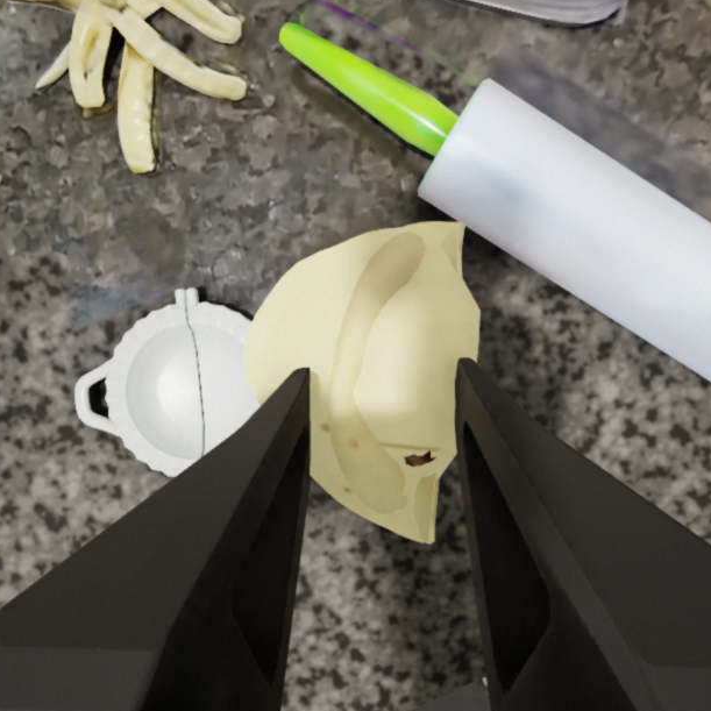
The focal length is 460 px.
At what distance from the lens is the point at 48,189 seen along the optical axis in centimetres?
20.3

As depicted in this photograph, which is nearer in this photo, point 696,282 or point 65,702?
point 65,702

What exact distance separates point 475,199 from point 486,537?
4.72 inches

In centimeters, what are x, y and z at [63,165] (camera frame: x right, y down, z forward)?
(-12.7, -8.3, 20.2)

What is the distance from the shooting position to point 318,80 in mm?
200

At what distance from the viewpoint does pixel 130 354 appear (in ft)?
0.649

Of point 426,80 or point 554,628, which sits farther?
point 426,80

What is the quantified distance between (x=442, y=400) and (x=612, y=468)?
14.7 centimetres

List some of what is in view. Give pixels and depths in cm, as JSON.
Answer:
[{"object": "rolling pin", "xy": [585, 217], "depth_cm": 15.9}, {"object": "yellow dough round", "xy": [399, 335], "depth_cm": 11.2}]

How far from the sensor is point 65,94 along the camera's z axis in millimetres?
200

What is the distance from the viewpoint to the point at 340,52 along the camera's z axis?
171 mm

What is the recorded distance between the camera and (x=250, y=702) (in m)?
0.071

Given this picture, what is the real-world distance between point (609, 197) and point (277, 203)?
0.131 metres

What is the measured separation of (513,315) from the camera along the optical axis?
0.208 m

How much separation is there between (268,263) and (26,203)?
0.108 meters

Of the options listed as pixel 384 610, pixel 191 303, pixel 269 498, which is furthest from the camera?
pixel 384 610

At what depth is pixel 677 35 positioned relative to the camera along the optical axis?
199 mm

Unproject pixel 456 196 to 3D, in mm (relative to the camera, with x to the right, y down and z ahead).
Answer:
(37, -59, 169)
